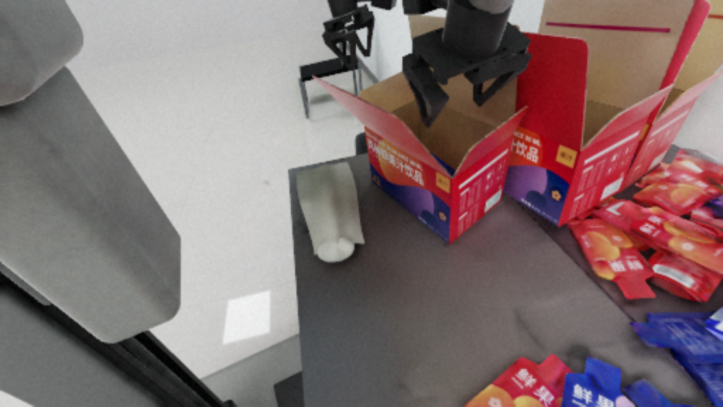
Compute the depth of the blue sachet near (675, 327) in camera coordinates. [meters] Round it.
around 0.36 m

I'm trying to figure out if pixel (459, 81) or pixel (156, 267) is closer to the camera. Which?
pixel (156, 267)

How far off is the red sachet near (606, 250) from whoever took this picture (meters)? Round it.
around 0.45 m

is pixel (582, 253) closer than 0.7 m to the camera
yes

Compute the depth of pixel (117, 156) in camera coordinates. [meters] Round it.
around 0.38 m

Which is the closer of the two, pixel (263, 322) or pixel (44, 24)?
pixel (44, 24)

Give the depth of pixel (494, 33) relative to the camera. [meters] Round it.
around 0.29 m

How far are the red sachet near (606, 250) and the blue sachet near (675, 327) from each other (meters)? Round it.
around 0.12 m

